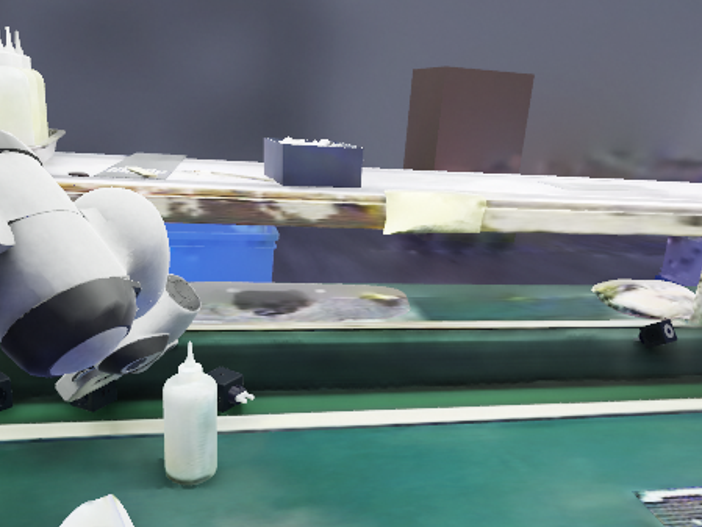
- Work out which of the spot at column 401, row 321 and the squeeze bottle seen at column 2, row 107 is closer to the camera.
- The squeeze bottle seen at column 2, row 107, by the look of it.
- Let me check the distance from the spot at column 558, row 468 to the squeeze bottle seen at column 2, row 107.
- About 1038 mm, straight-line.
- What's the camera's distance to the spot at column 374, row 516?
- 827 mm from the camera.
